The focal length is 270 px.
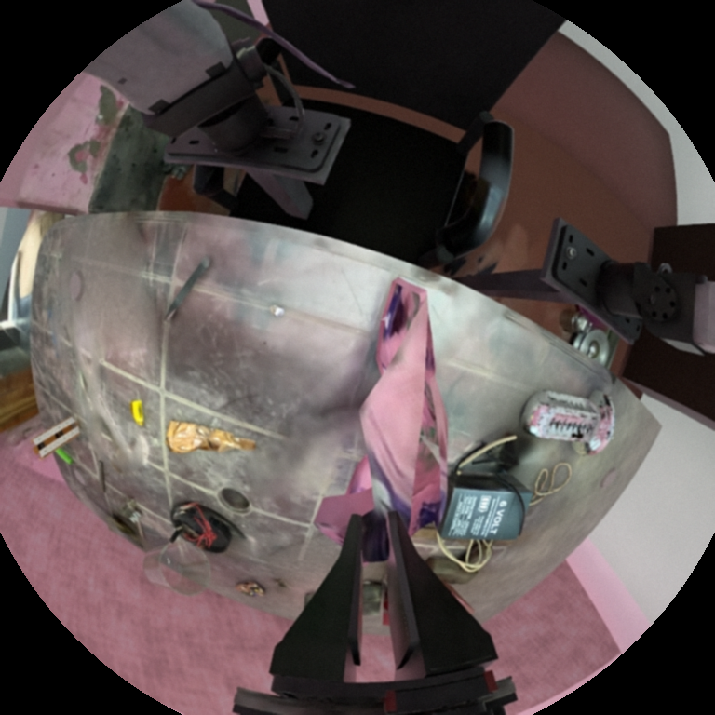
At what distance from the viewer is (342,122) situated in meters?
0.20

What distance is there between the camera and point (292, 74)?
38.4 cm

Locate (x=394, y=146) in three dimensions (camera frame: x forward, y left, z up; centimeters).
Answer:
(49.4, -8.4, 48.2)

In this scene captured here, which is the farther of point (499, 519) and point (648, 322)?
point (499, 519)

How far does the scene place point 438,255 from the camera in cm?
41.3

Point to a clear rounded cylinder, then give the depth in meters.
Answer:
(184, 568), 0.371 meters

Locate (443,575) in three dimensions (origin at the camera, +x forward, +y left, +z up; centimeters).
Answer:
(32.7, -13.8, -35.1)

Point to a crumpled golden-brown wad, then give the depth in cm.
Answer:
(181,434), 29.1 cm

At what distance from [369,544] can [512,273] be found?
0.53m

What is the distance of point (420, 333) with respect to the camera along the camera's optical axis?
0.13 m

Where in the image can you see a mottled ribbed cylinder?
(586, 414)

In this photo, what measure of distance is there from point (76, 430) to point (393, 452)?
0.58 meters

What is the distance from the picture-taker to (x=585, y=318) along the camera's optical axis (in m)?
0.94

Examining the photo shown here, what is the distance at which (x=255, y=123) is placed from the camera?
173 mm

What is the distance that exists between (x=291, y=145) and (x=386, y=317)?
192 mm

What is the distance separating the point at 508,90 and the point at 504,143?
1.17 m

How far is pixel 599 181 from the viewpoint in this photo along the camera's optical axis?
2.748ft

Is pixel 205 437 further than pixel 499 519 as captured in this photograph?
Yes

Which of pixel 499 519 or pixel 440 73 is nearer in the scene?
pixel 499 519

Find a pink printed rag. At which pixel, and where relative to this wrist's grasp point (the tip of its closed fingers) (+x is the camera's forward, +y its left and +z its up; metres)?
(393, 402), offset (0.010, -0.008, 0.064)

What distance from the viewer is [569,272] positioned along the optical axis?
0.23m
